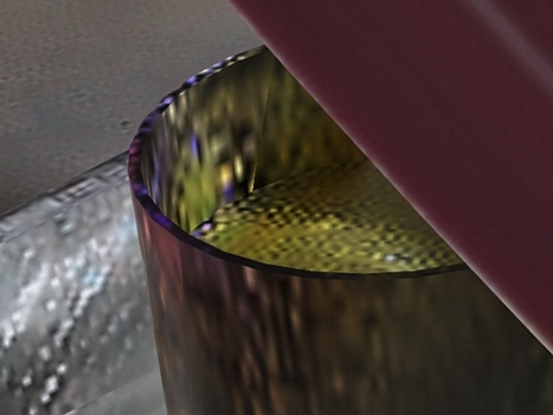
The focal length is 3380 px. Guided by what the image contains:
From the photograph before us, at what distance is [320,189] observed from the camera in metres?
0.57

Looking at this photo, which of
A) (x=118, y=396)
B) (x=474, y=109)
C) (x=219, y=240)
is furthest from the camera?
(x=118, y=396)

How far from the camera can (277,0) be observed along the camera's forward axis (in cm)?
36.2

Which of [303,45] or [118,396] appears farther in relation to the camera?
[118,396]

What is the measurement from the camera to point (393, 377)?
508mm

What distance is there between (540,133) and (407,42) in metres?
0.02

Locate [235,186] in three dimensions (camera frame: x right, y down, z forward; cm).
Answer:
(-0.7, -0.3, 56.6)

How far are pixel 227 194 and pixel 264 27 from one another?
0.20 m

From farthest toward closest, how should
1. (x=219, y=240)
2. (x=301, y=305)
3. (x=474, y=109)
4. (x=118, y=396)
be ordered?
(x=118, y=396) → (x=219, y=240) → (x=301, y=305) → (x=474, y=109)

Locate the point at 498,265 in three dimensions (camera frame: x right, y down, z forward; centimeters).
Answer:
(2.3, 0.6, 35.7)

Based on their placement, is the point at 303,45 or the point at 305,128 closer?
the point at 303,45

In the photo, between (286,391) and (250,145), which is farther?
(250,145)

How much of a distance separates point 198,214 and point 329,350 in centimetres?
6.1

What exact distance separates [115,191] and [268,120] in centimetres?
7.3

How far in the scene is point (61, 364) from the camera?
2.068ft

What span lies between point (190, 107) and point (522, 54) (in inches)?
8.02

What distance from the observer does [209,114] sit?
55.7 cm

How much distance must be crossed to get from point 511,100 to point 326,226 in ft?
0.68

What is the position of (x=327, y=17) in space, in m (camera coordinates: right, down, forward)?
(0.005, -0.020, 0.358)

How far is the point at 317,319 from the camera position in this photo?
505mm

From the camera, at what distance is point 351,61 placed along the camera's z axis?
1.175ft

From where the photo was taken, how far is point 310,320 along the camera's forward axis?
505 mm

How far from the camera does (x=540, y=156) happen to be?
13.80 inches
